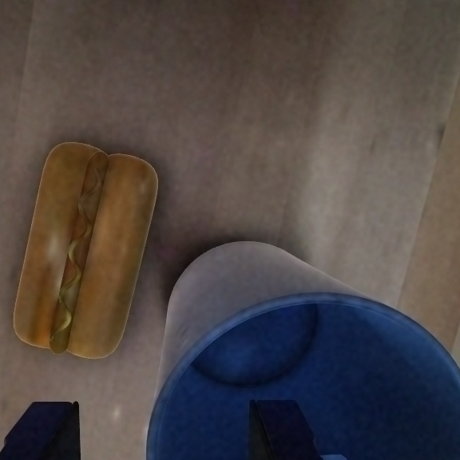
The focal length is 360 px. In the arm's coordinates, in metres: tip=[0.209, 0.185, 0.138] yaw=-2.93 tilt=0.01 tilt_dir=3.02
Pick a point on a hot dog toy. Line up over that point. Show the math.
Hot dog toy: pixel (105, 196)
Spot straight below the gripper: (172, 316)
Offset right in the image ≈ -0.027 m
Offset up in the image ≈ 0.059 m
Image right, in the arm's axes = (cos(yaw), sin(yaw)) = (cos(-2.93), sin(-2.93)) = (-0.978, -0.210)
Image up, in the arm's axes = (-sin(yaw), cos(yaw)) = (0.210, -0.978)
Move = offset right × image right + offset up × image up = -0.027 × (-0.978, -0.210) + 0.059 × (0.210, -0.978) = (0.039, -0.052) m
New position = tip + move = (0.209, 0.185) + (0.039, -0.052) = (0.248, 0.133) m
Distance to move = √(0.039² + (-0.052)²) = 0.065 m
Lined up to begin with (within 0.02 m)? 0.065 ≥ 0.02, so no
